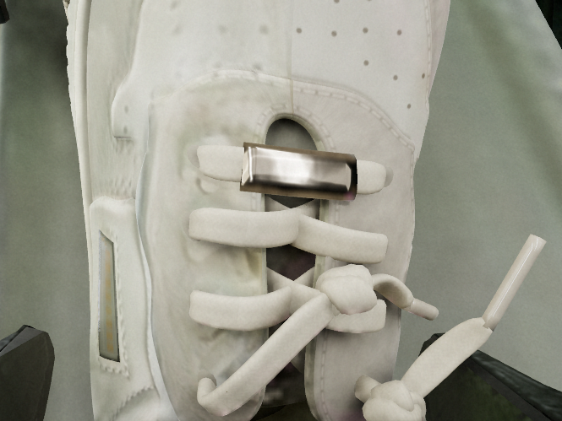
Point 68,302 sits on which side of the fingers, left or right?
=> Hmm, left.
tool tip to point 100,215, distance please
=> About 4 centimetres.
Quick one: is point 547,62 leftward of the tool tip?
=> no
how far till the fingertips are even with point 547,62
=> 19 centimetres from the fingertips.
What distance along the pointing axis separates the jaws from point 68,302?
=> 5 centimetres more.
